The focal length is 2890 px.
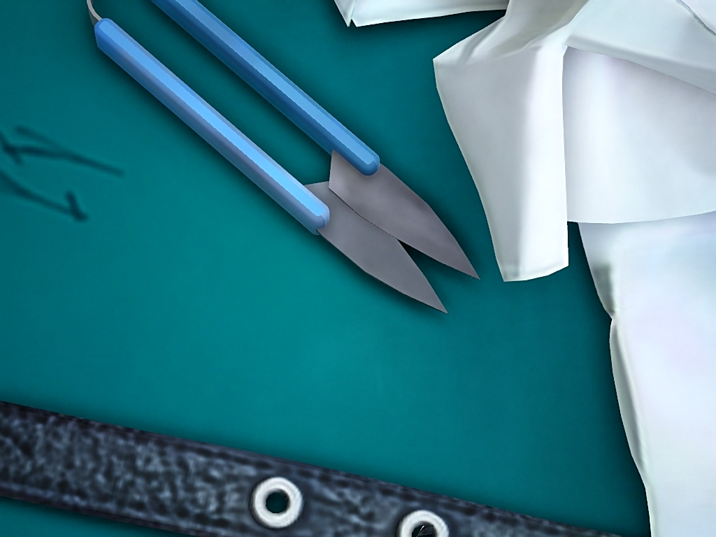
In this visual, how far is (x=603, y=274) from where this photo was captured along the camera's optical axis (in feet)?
1.954

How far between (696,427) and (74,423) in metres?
0.126

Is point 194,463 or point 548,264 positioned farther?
point 194,463

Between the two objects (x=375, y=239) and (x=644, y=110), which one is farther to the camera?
(x=375, y=239)

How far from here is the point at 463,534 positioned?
23.10 inches

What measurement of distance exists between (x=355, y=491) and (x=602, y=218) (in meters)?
0.076

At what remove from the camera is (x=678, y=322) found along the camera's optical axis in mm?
585

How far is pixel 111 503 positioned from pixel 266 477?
32 mm

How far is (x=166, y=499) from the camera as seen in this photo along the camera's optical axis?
58.8 cm

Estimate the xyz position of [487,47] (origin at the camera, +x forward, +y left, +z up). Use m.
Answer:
(0.582, -0.026, 0.045)

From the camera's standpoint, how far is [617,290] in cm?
59.2

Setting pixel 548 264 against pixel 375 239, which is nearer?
pixel 548 264

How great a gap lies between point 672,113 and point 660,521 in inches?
3.17

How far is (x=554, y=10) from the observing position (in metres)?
0.596

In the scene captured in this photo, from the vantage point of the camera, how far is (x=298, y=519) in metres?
0.587

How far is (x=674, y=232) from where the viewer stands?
59.9 centimetres

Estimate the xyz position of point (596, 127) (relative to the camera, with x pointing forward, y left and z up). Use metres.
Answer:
(0.566, -0.047, 0.028)
